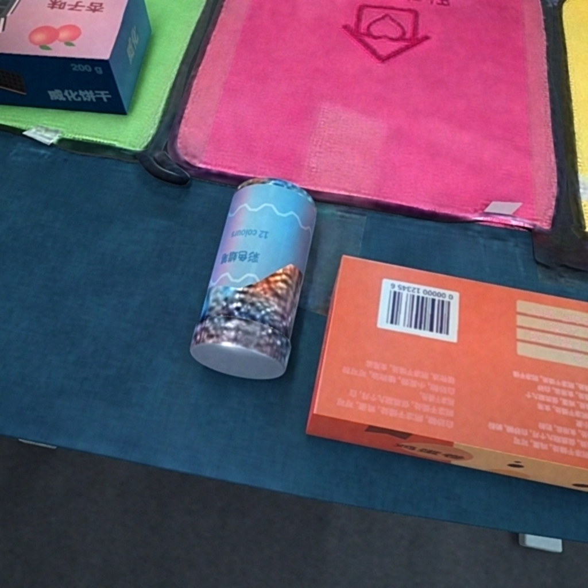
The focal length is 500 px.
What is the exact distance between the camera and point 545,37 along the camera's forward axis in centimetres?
43.3

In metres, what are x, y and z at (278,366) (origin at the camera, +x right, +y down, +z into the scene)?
(-0.008, 0.038, 0.260)

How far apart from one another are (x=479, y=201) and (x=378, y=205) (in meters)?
0.072

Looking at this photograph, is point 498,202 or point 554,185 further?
point 554,185

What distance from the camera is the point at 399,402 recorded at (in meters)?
0.237

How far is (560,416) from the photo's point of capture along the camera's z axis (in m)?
0.237

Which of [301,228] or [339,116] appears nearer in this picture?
[301,228]

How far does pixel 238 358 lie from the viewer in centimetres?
26.1

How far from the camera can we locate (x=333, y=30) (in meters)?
0.426

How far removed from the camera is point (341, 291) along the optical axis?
26.2 centimetres

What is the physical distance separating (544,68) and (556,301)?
0.253 meters

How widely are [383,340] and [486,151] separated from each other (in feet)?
0.667

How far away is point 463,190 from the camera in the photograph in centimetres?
35.5

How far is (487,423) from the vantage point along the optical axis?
0.234 meters

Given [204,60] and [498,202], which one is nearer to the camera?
[498,202]

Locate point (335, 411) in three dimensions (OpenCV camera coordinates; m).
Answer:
(0.019, 0.055, 0.233)

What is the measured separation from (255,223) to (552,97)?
11.21 inches

